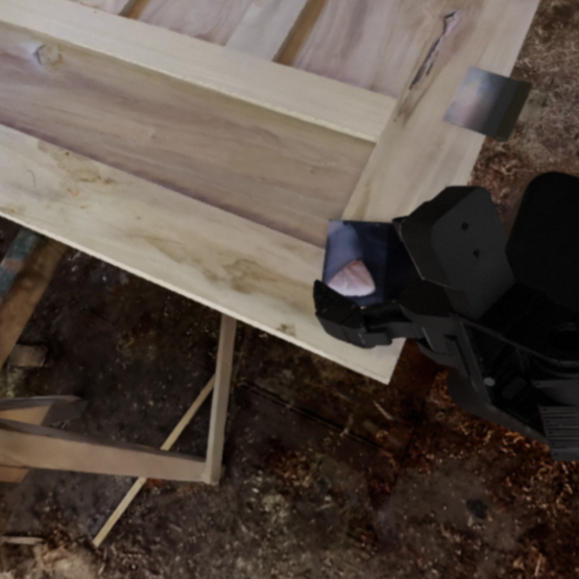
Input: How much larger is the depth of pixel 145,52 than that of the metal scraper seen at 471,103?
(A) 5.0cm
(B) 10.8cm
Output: (B)
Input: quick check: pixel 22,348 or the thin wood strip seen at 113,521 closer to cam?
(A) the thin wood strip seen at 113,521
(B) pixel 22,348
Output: (A)
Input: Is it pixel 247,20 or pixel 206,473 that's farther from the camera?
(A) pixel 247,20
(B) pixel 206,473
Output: (B)
